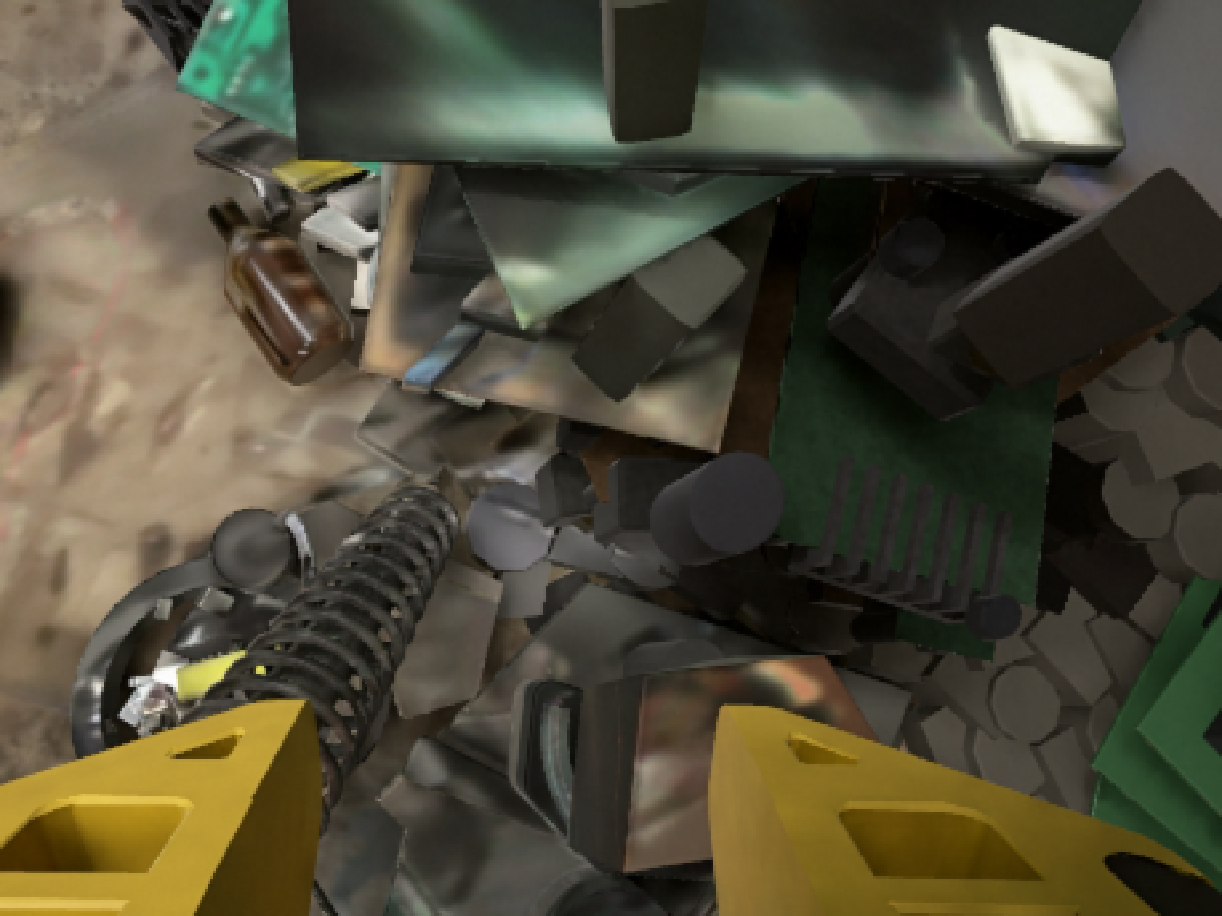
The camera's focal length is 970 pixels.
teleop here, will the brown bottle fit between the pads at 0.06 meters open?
yep
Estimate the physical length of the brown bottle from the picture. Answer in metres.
0.063 meters
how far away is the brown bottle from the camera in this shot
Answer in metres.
0.295 meters
